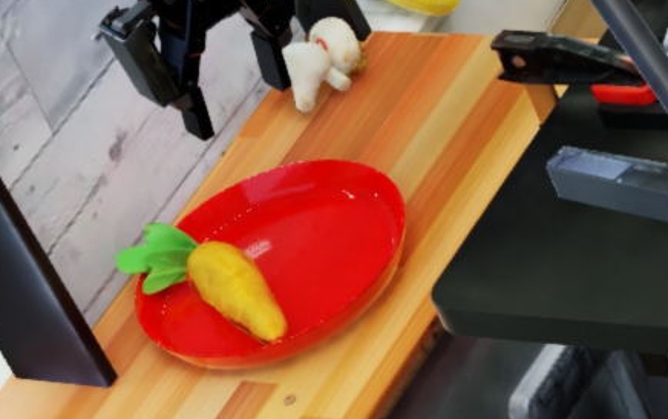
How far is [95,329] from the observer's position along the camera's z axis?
8.528ft

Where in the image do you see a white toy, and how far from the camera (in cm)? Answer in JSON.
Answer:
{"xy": [339, 62], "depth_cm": 269.7}

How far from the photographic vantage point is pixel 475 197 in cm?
255.3

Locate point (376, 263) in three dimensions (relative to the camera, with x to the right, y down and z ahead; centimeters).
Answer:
(2.6, 3.3, 253.4)

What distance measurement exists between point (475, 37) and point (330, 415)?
358mm

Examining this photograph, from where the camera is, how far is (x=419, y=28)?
2.726 m

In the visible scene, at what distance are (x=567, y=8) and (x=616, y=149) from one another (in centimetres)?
56.4

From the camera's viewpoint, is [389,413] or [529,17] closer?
[389,413]

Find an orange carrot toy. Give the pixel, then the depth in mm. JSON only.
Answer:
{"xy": [227, 287], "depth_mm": 2516}

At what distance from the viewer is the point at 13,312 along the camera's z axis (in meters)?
2.540

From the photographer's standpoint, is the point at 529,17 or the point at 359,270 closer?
the point at 359,270

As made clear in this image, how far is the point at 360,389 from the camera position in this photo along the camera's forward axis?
244.7 cm

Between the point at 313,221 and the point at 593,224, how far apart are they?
0.371 metres

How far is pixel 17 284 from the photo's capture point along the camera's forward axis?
2.516m

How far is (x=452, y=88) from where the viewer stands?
265.6 centimetres

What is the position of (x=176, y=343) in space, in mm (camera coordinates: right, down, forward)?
(-98, 83, 2549)

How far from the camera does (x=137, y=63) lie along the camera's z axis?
239.4 cm

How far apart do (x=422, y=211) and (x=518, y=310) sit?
34.9cm
